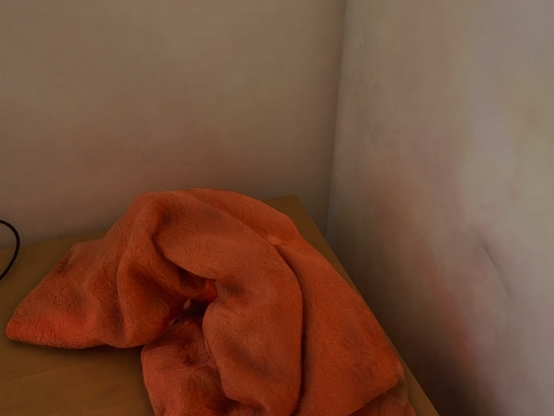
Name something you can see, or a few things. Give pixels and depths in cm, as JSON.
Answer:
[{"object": "orange towel", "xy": [319, 368], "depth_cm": 61.4}]

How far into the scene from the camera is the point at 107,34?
0.765 metres

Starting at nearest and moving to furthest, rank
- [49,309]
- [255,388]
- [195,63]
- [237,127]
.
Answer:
[255,388] → [49,309] → [195,63] → [237,127]

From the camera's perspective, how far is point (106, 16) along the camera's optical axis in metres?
0.754

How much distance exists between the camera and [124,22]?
2.509 feet

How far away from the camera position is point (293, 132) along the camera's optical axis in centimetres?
93.0

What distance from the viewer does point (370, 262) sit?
36.13 inches

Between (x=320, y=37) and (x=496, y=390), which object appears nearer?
(x=496, y=390)

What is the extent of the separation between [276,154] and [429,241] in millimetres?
267

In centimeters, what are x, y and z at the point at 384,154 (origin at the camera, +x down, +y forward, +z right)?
(-6.2, 82.4, 12.3)

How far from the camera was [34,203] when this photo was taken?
2.793 feet

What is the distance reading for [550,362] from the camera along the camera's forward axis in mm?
596

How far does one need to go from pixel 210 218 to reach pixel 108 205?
0.827 ft

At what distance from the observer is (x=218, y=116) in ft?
2.873

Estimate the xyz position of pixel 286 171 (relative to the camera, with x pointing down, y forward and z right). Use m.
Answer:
(-0.050, 0.963, 0.013)

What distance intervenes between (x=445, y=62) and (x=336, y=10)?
226 millimetres

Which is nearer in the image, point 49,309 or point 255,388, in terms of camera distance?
point 255,388

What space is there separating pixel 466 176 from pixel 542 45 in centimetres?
15.9
